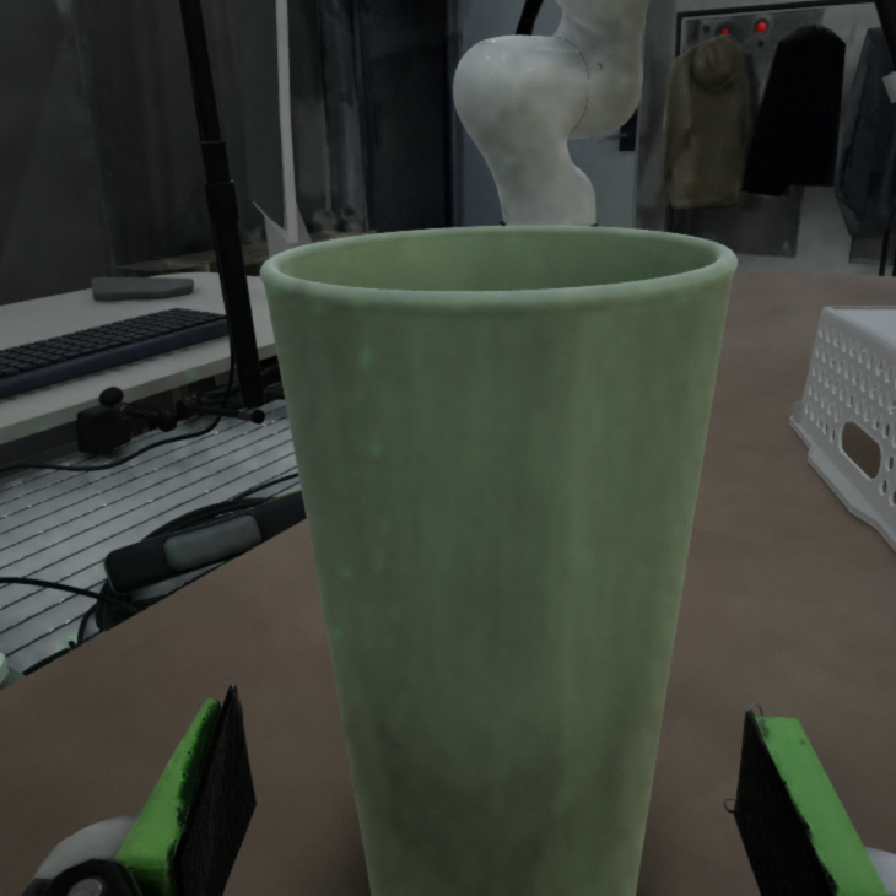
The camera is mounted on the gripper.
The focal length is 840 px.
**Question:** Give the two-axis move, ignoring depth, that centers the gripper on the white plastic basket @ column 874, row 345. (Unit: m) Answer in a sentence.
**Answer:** Move 0.184 m right and 0.012 m up to align with the white plastic basket @ column 874, row 345.

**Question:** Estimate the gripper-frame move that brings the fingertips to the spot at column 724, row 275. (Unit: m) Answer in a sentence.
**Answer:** The fingertips will meet the spot at column 724, row 275 after a gripper-frame move of 0.036 m right, 0.081 m up and 0.006 m forward.

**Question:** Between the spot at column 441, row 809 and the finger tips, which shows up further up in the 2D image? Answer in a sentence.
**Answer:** The finger tips are further up in the 2D image.

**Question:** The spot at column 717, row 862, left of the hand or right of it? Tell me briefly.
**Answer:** Right, as far as I can tell.

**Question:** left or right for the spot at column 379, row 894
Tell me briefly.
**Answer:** The spot at column 379, row 894? left.

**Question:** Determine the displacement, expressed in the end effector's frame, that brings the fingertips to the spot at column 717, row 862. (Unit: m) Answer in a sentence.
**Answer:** In the gripper's own frame, the offset from the fingertips to the spot at column 717, row 862 is 0.059 m right, 0.074 m down and 0.044 m forward.

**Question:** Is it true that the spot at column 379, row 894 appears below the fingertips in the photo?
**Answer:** Yes.

